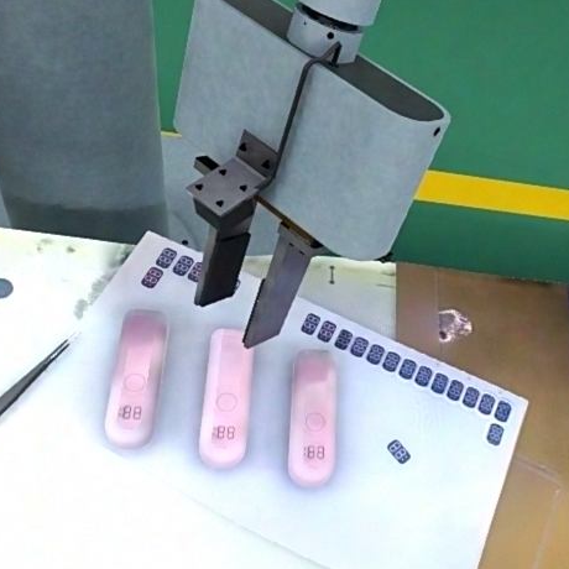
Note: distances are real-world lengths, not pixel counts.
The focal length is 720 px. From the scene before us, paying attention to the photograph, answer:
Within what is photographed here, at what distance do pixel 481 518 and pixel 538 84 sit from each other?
1.622 metres

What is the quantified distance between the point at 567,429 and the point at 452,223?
1.083 metres

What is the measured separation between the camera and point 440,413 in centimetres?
52.4

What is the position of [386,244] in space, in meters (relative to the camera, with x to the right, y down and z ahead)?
(0.056, -0.021, 0.383)

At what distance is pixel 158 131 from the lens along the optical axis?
77.8 cm

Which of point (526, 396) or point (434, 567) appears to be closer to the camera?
point (434, 567)

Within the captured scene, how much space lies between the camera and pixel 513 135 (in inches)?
68.47

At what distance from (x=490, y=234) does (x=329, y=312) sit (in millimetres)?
1105

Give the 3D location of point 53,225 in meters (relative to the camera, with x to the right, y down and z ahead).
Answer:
(-0.231, -0.059, 0.792)

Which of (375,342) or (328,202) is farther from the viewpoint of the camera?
(375,342)

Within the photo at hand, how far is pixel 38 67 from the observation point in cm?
61.2

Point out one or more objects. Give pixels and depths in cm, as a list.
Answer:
- pink case [145,385]: 49.0 cm

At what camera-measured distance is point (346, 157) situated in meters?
0.355

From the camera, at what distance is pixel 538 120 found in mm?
1779

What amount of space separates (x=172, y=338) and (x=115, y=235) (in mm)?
314

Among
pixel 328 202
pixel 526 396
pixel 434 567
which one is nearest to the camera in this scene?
pixel 328 202

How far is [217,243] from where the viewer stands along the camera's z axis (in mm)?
453

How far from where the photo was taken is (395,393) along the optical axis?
53.0cm
